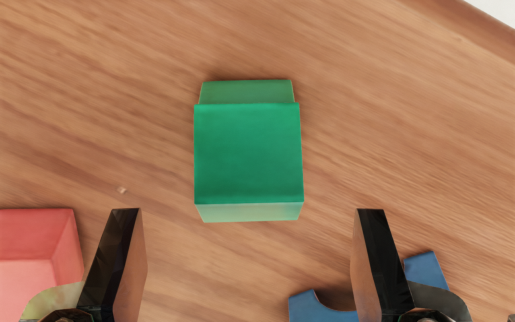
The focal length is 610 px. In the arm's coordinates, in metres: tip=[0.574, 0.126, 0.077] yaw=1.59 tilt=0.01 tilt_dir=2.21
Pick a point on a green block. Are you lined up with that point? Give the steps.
Green block: pixel (258, 148)
Going straight down, the gripper lands at: (248, 208)
Gap right in the picture ≈ 0.003 m
Gap up in the picture ≈ 0.016 m
Picture right, in the arm's axes = (cos(yaw), sin(yaw)) = (cos(1.59), sin(1.59)) = (-0.019, 1.000)
Picture up, in the arm's axes = (-sin(yaw), cos(yaw)) = (-1.000, -0.019)
Move = gap right × picture right + gap up × picture up = 0.003 × (-0.019, 1.000) + 0.016 × (-1.000, -0.019) = (-0.016, 0.003) m
Goal = tip + move = (0.574, 0.126) + (-0.016, 0.003) = (0.558, 0.129) m
Distance to move = √((-0.016)² + 0.003²) = 0.016 m
Lined up (within 0.02 m)? 0.016 < 0.02, so yes
